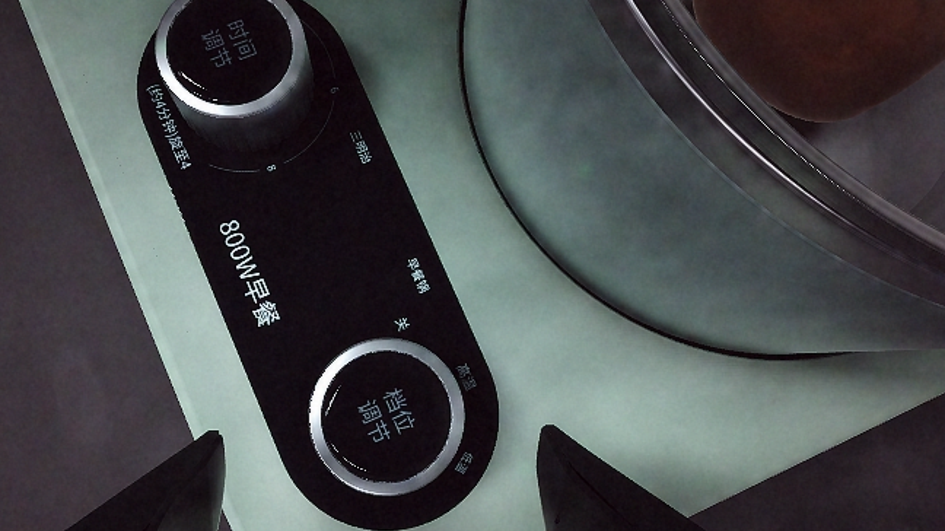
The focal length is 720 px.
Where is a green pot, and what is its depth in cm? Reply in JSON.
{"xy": [699, 270], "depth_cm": 12.3}
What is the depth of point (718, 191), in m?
0.097
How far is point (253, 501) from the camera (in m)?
0.161
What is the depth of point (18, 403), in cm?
21.4
